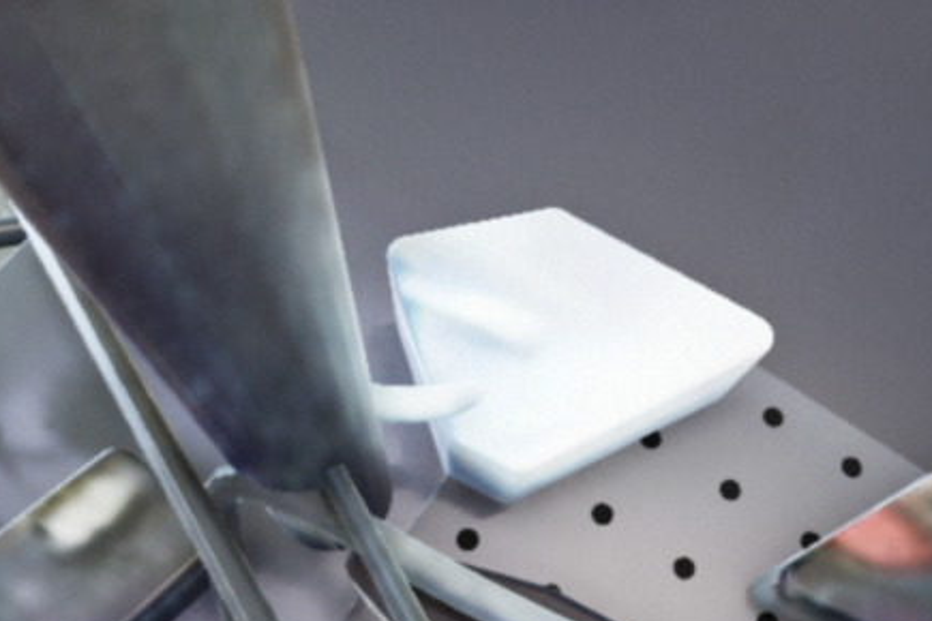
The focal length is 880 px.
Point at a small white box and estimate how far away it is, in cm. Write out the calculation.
Position in the image: (570, 362)
Endpoints: (544, 210), (623, 447)
Size in the image = √((623 - 544)² + (447 - 210)²) = 250 px
Physical size ≈ 6.2 cm
Distance from the camera = focal length · physical size / size in the image = 880 · 6.2 / 250 = 21.8 cm
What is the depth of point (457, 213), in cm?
26.6
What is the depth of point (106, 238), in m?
0.081
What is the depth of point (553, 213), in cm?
21.2
